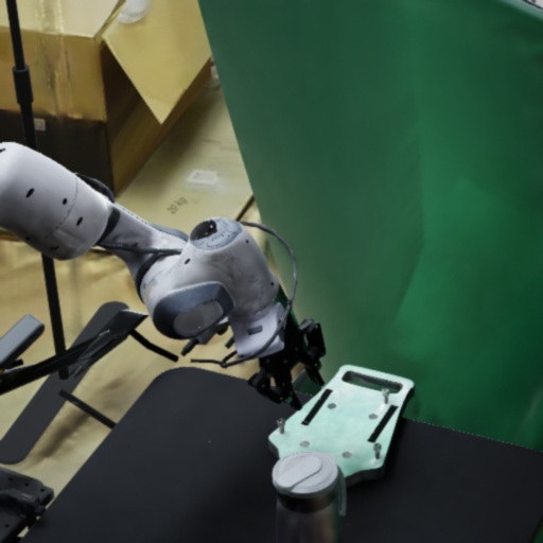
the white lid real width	0.09 m
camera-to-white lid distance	2.49 m
